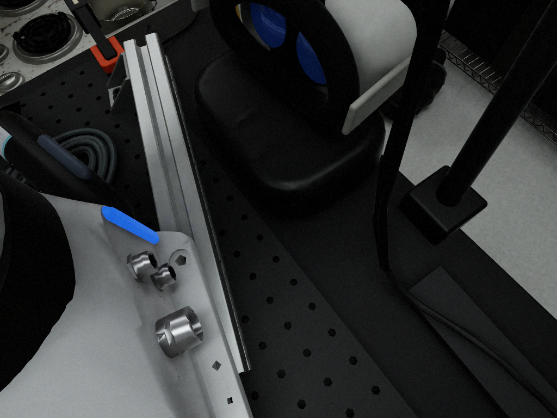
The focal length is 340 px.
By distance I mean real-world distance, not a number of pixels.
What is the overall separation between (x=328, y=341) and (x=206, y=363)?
10.0 cm

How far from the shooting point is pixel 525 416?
24.1 cm

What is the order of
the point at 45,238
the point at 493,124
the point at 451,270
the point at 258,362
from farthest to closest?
1. the point at 451,270
2. the point at 258,362
3. the point at 493,124
4. the point at 45,238

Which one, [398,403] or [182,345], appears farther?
[398,403]

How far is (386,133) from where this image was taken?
1179 millimetres

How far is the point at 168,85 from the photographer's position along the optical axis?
33.1 cm

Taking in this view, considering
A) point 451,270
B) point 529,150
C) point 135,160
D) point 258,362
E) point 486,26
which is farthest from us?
point 529,150

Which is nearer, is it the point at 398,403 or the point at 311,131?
the point at 398,403

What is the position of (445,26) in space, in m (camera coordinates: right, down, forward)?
(0.571, -0.623, 1.154)

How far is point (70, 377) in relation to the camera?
140mm

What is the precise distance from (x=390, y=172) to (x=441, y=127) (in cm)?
109.7

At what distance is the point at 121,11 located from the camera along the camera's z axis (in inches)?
29.62

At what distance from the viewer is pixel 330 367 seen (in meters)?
0.262

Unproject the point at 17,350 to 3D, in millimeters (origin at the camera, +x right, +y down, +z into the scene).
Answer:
(-97, 53, 126)

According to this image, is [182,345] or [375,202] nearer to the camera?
[182,345]

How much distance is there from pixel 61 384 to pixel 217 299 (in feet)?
0.381

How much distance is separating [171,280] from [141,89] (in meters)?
0.210

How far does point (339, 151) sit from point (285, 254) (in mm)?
102

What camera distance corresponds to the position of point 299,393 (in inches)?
10.09

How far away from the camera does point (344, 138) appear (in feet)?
0.971

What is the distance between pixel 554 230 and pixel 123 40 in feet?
3.960

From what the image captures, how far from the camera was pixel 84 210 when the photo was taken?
0.588 feet

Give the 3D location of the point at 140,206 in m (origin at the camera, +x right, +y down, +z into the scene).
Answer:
(-0.135, -0.002, 0.330)
